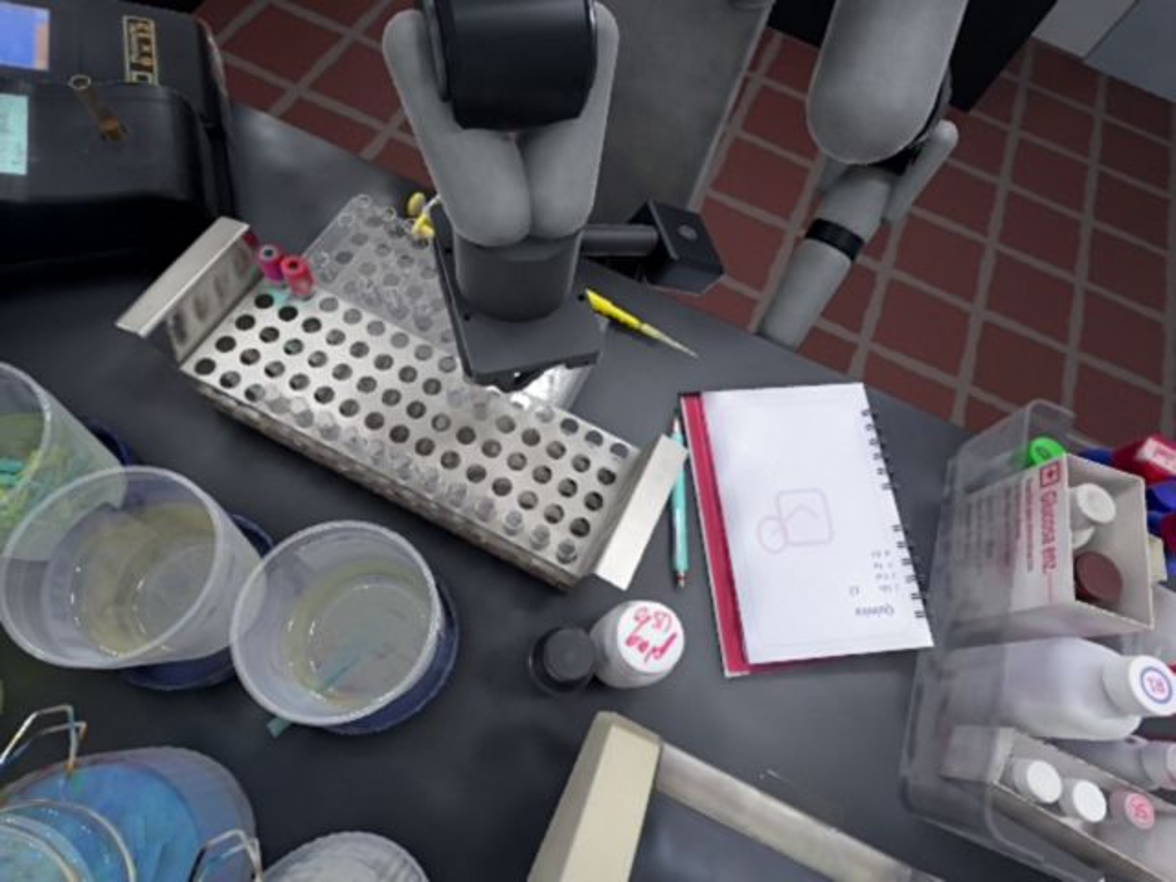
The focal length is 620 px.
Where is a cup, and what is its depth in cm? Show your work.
Location: (149, 598)
Edges: (130, 466), (130, 667)
Size in pixels = 667 - 466 = 201 px
Physical size ≈ 10.1 cm
Depth = focal length * physical size / size in pixels = 620 * 10.1 / 201 = 31.2 cm
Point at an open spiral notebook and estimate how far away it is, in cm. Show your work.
Location: (791, 467)
Edges: (786, 387), (830, 659)
Size in pixels = sqrt((830 - 786)^2 + (659 - 387)^2) = 276 px
Physical size ≈ 20.5 cm
Depth = focal length * physical size / size in pixels = 620 * 20.5 / 276 = 46.1 cm
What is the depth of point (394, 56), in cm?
21.5
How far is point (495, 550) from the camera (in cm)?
42.9
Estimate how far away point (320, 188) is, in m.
0.538
